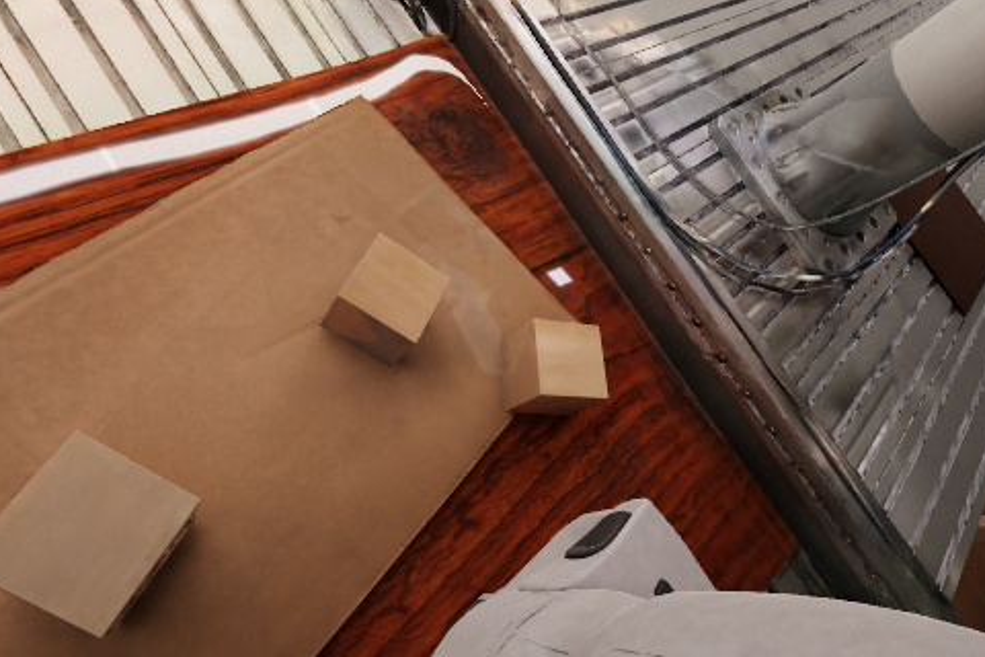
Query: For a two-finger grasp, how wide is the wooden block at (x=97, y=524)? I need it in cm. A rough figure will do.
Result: 6
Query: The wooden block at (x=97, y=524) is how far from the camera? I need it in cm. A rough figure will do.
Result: 25
